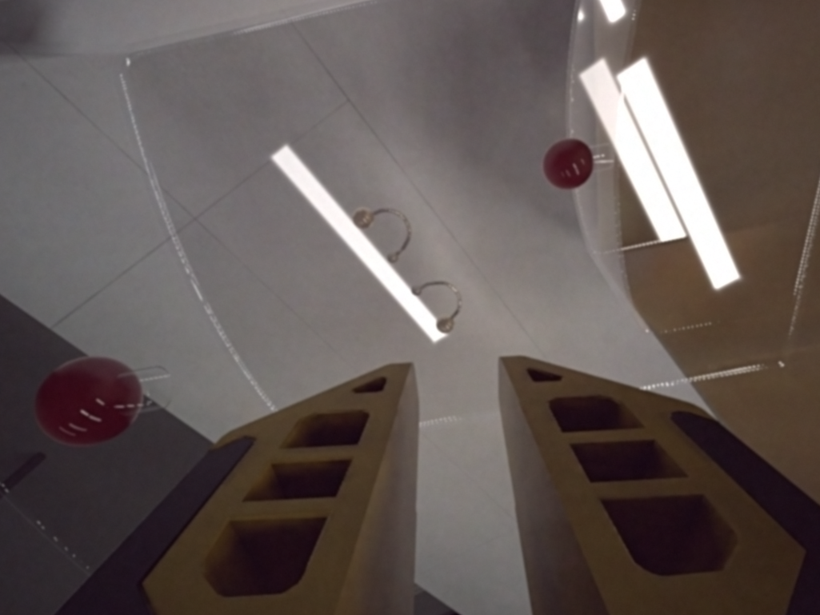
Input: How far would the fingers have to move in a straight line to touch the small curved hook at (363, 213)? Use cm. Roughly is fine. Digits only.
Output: 4
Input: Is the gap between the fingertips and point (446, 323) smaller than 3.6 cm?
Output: yes
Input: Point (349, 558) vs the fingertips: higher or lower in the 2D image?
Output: lower
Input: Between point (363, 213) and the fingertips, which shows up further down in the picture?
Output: the fingertips
